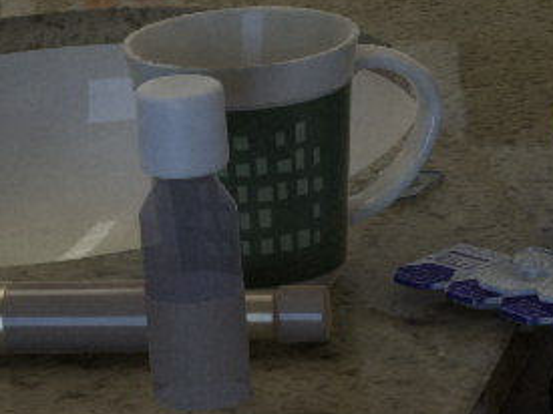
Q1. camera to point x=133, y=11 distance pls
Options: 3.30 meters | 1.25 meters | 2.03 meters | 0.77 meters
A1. 2.03 meters

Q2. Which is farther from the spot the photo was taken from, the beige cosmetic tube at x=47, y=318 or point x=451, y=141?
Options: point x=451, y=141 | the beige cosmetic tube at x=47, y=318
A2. point x=451, y=141

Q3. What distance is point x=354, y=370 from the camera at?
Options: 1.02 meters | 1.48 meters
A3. 1.48 meters

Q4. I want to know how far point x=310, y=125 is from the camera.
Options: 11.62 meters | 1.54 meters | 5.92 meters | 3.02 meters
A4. 1.54 meters

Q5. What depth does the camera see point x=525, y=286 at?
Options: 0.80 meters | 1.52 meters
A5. 1.52 meters

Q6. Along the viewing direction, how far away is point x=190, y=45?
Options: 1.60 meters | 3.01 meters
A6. 1.60 meters

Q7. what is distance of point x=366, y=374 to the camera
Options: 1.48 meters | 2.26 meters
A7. 1.48 meters

